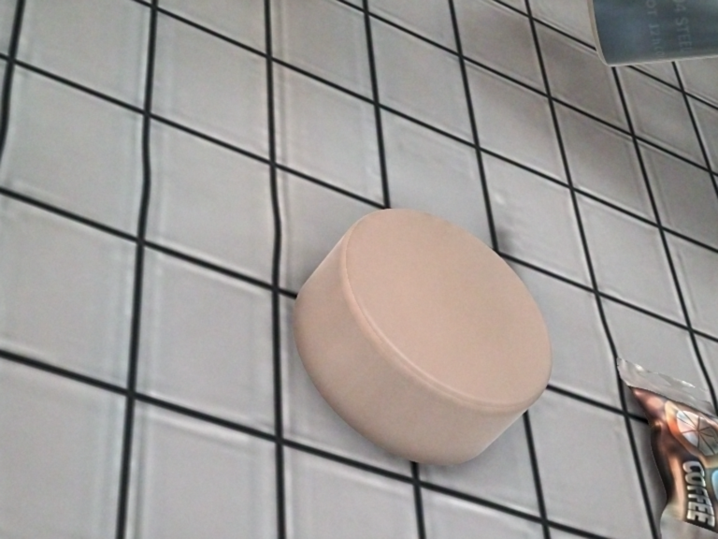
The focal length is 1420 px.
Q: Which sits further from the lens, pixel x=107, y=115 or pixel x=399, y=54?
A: Pixel x=399, y=54.
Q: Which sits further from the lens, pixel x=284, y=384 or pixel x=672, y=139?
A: Pixel x=672, y=139.
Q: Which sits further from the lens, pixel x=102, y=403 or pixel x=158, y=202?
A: Pixel x=158, y=202.
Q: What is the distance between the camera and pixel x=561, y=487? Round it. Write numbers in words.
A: Thirty-seven centimetres.
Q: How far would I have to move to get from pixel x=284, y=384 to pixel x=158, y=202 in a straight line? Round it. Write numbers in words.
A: Six centimetres.
